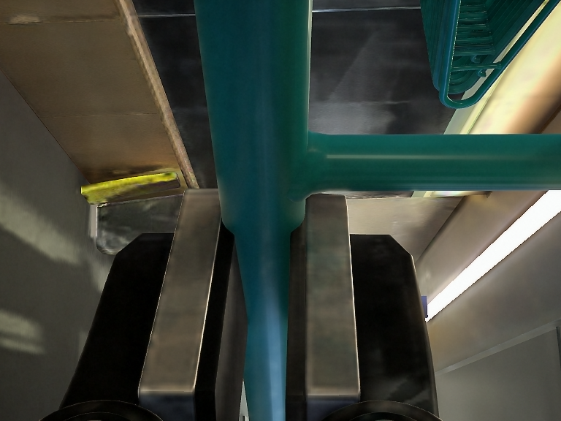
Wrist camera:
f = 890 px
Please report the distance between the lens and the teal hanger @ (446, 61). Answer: roughly 86.6 centimeters
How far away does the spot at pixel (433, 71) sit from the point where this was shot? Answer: roughly 92.0 centimeters
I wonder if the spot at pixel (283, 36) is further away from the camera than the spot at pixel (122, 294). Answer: no
